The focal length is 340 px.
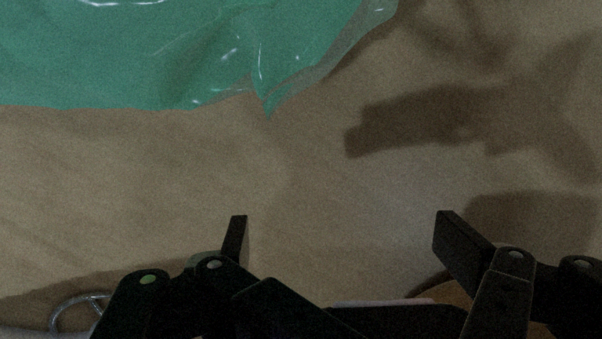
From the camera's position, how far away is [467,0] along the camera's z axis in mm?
185

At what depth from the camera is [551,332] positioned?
115mm

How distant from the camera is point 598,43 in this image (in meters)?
0.203

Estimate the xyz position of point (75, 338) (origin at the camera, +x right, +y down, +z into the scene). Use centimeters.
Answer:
(-21.5, 16.1, 32.7)

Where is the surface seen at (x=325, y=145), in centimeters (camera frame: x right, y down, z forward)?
(1.7, -1.6, 23.2)

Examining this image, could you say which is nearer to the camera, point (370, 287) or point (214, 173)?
point (214, 173)

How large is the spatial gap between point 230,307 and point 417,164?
7.39 inches

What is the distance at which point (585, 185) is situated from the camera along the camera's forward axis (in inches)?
10.45

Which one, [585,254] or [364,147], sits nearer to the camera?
[364,147]

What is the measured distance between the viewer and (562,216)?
0.283m

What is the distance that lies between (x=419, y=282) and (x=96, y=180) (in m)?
0.283

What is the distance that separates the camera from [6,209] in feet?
0.808

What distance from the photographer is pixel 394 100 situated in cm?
21.6

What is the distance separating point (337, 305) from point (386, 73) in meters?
0.152

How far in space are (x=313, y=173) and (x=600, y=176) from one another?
21.9cm

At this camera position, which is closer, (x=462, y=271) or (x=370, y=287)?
(x=462, y=271)

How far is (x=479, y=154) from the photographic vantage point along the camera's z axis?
0.798 ft

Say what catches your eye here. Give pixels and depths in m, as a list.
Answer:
- paper towel holder [56, 334]: 0.326 m
